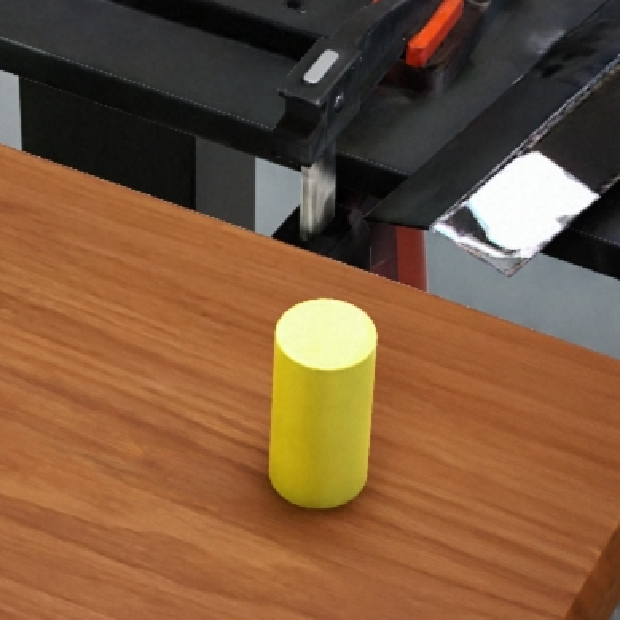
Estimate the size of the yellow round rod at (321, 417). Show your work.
Physical size ≈ 6.6 cm
Endpoints: (318, 508), (327, 299)
Size in pixels = √((327 − 318)² + (508 − 299)²) = 209 px
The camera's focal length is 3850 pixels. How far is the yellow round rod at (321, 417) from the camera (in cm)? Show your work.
Depth = focal length × physical size / size in pixels = 3850 × 6.6 / 209 = 121.6 cm
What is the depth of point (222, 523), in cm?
115.8
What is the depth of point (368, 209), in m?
1.375
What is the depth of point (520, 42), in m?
1.383
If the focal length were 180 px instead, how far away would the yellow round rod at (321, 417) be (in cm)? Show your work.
Depth = focal length × physical size / size in pixels = 180 × 6.6 / 209 = 5.7 cm
